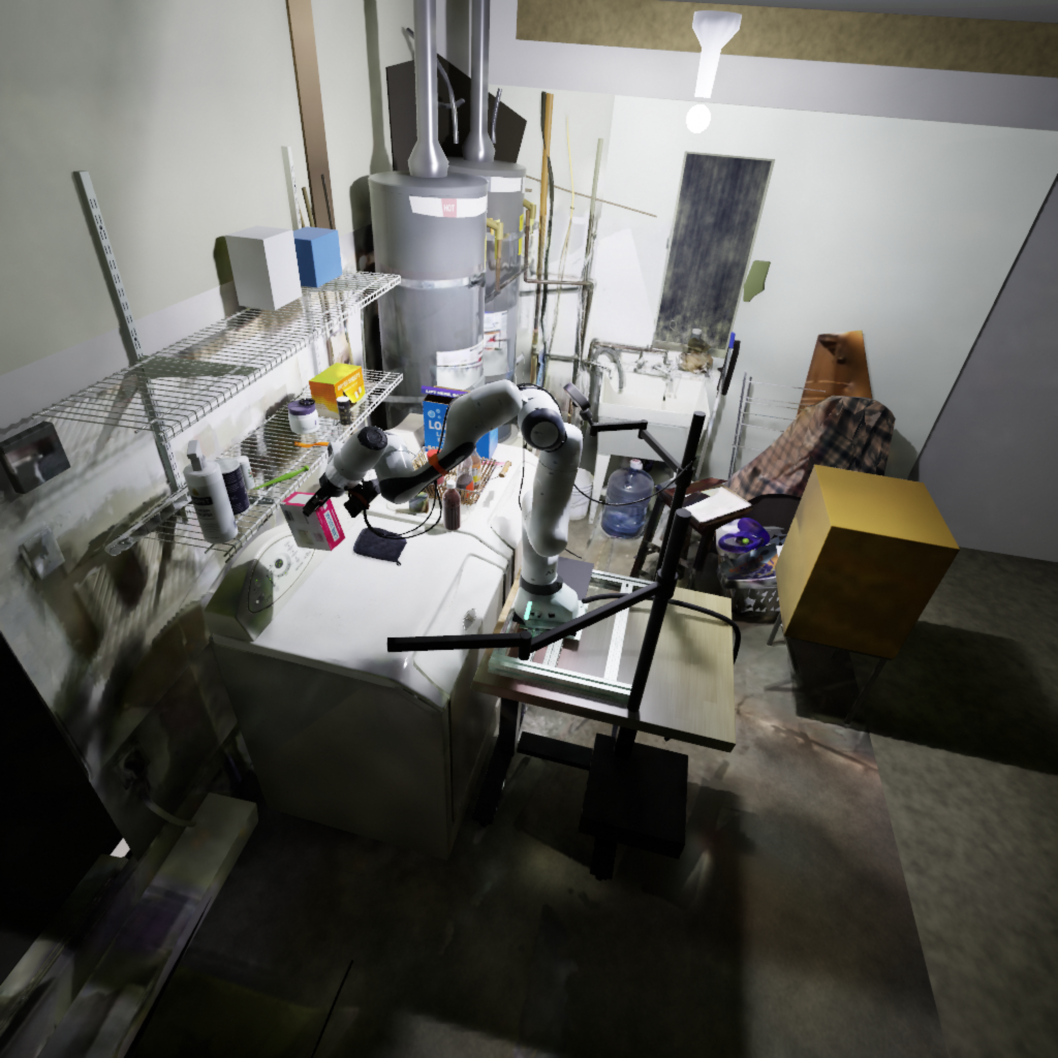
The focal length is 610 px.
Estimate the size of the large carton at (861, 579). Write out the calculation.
Actual size ≈ 71.8 cm
Edges: (847, 649), (884, 476)
Apparent size = √((884 − 847)² + (649 − 476)²) = 177 px
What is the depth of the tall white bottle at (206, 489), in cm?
153.6
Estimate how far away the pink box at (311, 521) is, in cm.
179.2
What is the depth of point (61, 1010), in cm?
166.8
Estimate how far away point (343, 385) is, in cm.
212.7
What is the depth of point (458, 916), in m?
2.009
